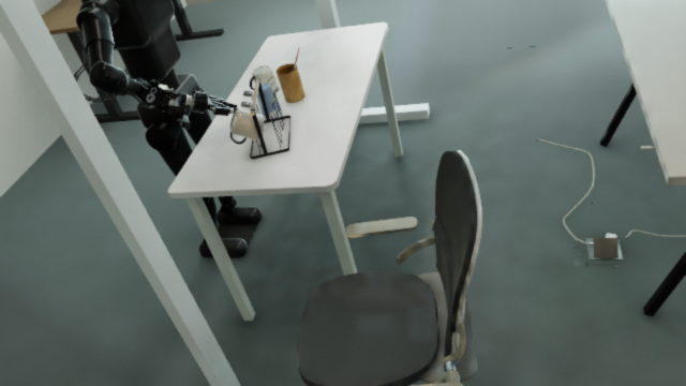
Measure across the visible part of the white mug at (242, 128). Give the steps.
True size ≈ 11.3 cm
Opposite edges: (237, 109), (245, 140)
Size in the image = √((245 - 237)² + (140 - 109)²) = 32 px
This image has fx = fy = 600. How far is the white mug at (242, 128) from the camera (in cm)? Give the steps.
Distance from the camera = focal length × true size / size in the image = 600 × 11.3 / 32 = 211.9 cm
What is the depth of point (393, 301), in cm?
181.1
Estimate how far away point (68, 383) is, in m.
2.42
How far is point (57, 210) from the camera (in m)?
3.47
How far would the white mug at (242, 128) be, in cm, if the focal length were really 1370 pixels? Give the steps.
Distance from the camera = focal length × true size / size in the image = 1370 × 11.3 / 32 = 483.8 cm
